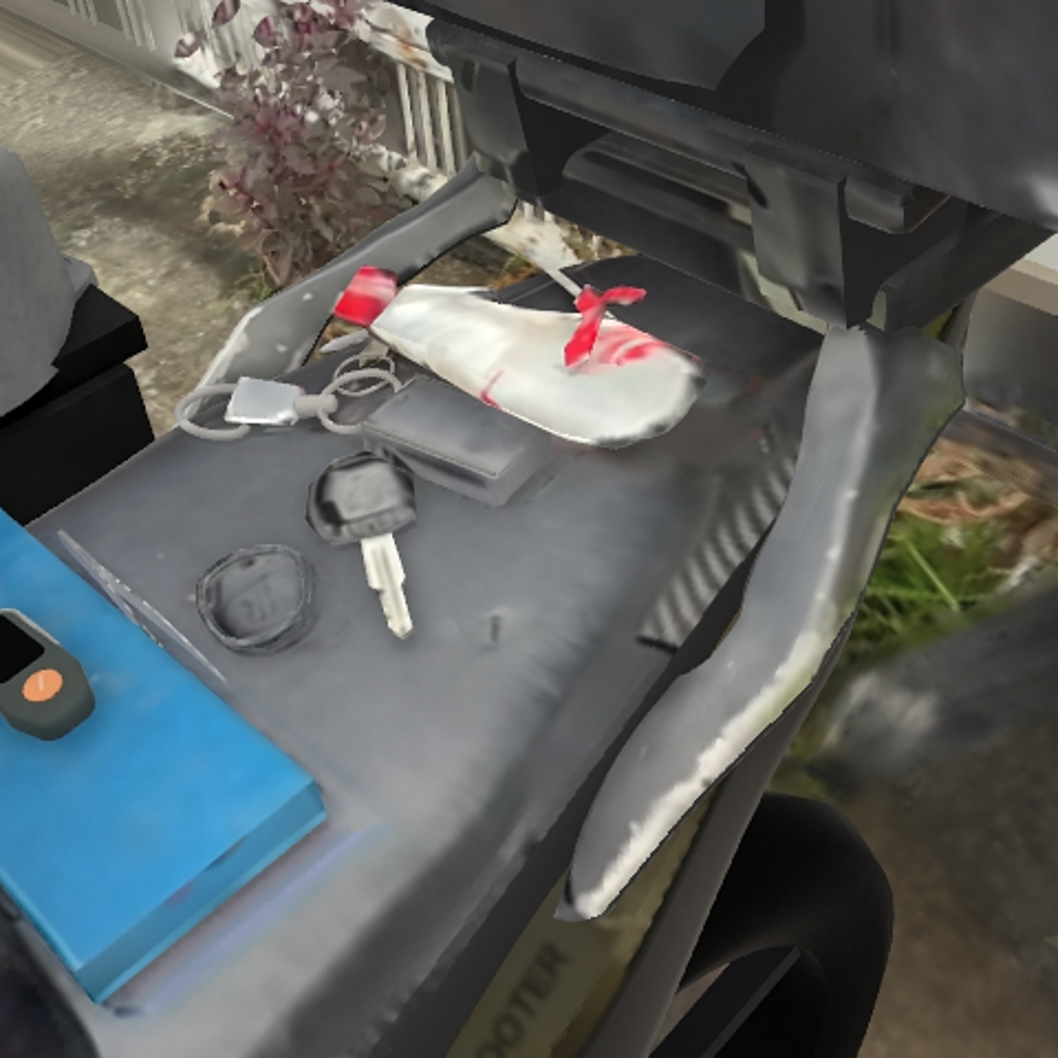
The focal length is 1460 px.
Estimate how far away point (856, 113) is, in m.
0.39
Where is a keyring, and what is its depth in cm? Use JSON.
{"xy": [289, 404], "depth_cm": 54.4}
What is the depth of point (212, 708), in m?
0.44
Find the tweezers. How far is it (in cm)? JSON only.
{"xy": [102, 578], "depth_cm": 50.2}
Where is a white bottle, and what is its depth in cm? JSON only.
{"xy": [594, 353], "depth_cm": 47.8}
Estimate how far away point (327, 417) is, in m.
0.53
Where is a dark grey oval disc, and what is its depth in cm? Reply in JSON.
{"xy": [230, 602], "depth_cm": 48.9}
